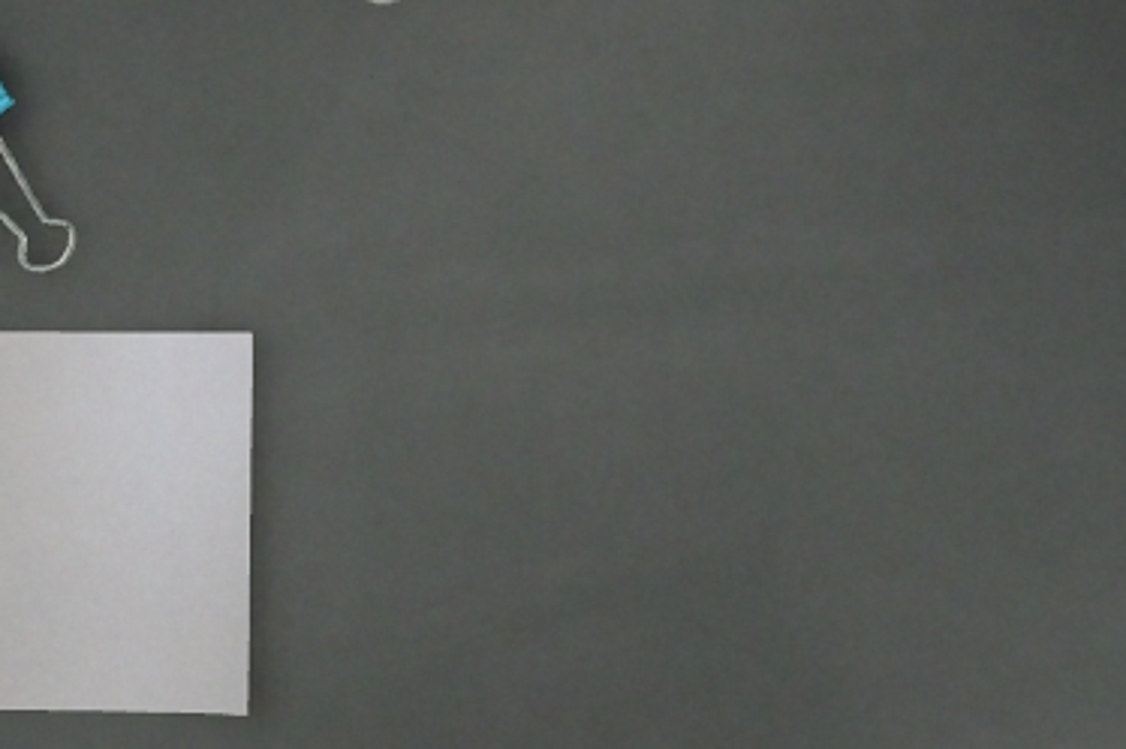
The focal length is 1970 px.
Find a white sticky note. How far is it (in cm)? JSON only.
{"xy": [136, 582], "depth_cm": 37.5}
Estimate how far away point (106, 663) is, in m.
0.38
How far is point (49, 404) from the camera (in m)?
0.38
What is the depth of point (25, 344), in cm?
38.0
